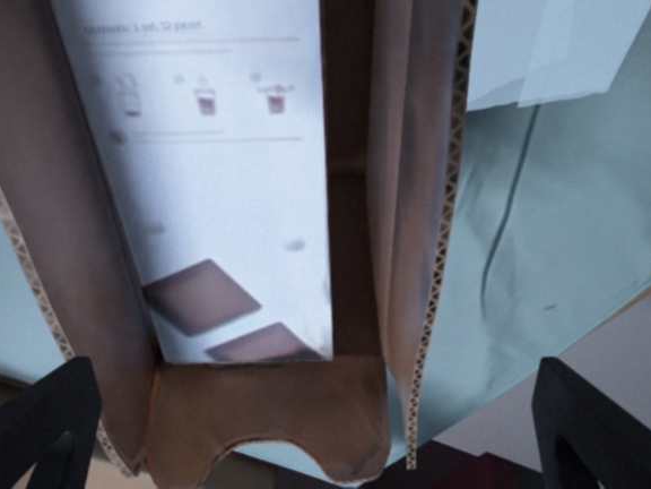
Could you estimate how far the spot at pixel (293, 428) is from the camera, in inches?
10.8

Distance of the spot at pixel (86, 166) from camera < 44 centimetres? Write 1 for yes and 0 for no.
1

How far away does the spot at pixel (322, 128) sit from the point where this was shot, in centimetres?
20.6

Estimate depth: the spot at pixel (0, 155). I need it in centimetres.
15.8

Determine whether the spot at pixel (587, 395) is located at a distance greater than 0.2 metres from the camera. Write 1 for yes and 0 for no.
0

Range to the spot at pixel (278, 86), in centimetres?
19.5

